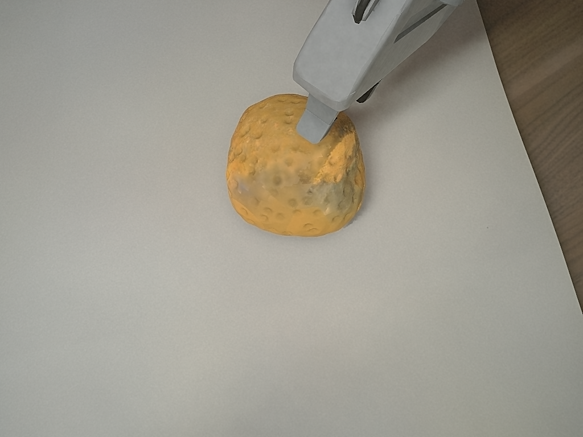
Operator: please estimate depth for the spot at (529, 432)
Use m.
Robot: Its depth is about 0.453 meters.
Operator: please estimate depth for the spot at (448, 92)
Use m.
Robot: Its depth is about 0.543 meters.
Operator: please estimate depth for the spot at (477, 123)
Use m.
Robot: Its depth is about 0.532 meters.
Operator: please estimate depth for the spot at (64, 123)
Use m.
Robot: Its depth is about 0.551 meters.
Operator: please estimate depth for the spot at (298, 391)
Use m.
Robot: Its depth is about 0.471 meters.
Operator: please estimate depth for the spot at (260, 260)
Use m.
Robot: Its depth is about 0.505 meters.
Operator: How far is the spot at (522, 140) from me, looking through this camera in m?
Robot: 0.539 meters, roughly.
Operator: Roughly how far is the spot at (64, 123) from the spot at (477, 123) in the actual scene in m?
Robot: I'd say 0.361 meters.
